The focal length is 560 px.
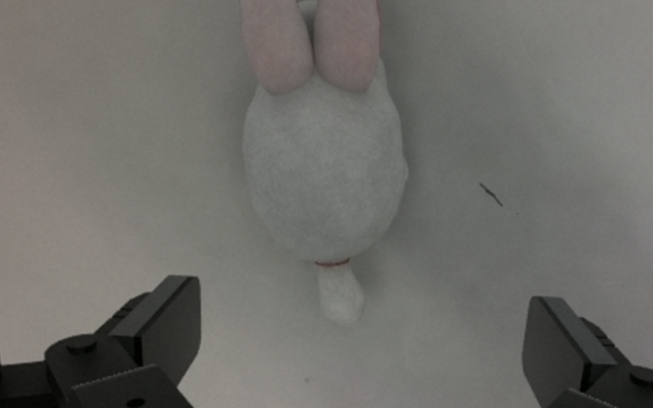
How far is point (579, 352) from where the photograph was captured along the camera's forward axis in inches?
4.20

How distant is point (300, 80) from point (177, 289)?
0.129 meters

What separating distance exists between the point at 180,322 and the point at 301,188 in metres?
0.119

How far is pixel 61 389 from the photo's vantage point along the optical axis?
0.089 metres

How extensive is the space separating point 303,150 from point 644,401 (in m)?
0.172

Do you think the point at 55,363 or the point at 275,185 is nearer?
the point at 55,363

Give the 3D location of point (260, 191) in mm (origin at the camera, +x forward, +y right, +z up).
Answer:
(256, -30, 6)

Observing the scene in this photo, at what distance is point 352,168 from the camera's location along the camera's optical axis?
24.2 centimetres

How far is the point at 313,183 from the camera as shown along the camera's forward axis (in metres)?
0.241

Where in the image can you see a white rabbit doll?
(337, 186)

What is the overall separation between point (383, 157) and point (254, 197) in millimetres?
63

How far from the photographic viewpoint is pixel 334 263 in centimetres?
27.5

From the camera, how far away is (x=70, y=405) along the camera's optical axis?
8.4 centimetres

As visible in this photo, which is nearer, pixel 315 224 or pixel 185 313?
pixel 185 313

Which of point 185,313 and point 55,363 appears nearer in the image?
point 55,363

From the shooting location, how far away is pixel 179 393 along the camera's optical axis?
3.14 inches

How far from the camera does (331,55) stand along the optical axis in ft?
0.751

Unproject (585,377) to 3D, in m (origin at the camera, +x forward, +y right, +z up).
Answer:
(0.104, 0.050, -0.033)
